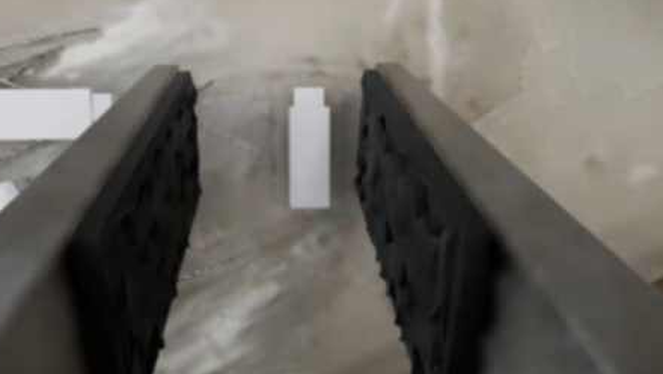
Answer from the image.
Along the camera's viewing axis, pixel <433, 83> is 113 millimeters out.
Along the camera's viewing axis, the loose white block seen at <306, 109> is 102 millimeters out.
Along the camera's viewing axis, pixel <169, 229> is 65 millimeters out.
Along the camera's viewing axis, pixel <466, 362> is 48 millimeters out.
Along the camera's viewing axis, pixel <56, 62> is 105 millimeters out.
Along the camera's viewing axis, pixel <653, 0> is 115 millimeters out.
